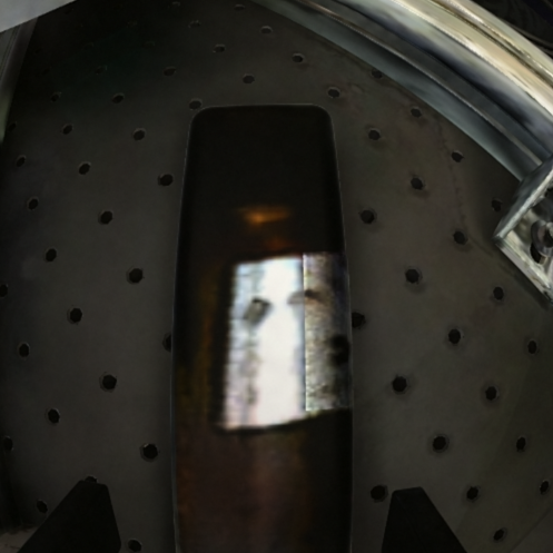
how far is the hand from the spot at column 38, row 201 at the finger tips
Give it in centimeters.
13 centimeters.
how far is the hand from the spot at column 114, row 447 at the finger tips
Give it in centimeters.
5 centimeters.
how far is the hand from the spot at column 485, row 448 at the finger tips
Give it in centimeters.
8 centimeters.
